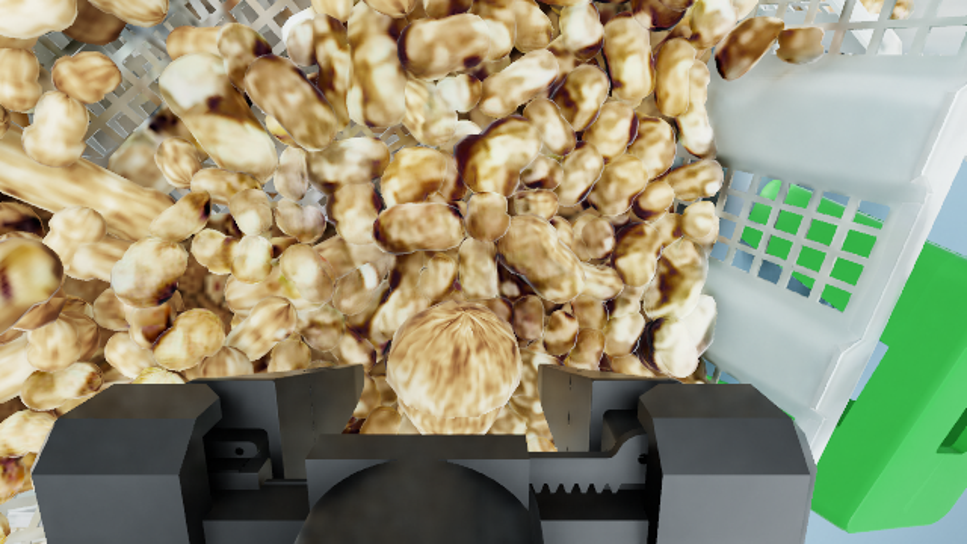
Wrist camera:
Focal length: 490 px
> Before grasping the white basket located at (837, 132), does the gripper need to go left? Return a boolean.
false
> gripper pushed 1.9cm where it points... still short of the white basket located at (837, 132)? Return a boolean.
true
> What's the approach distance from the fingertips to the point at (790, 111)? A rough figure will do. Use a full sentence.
The forward offset of the point at (790, 111) from the gripper's fingertips along the approach axis is 7cm.
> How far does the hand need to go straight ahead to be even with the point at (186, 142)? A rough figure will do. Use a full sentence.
The axial distance from the jaws to the point at (186, 142) is 4cm.
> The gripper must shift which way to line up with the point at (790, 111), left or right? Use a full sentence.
With the gripper as reference, the point at (790, 111) sits to the right.
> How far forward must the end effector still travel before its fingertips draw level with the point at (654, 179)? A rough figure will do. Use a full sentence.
The remaining forward travel before the fingers are even with the point at (654, 179) is 11cm.
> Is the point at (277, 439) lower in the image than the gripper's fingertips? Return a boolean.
True.
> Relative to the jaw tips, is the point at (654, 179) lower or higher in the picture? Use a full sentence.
In the picture, the point at (654, 179) appears higher than the jaw tips.
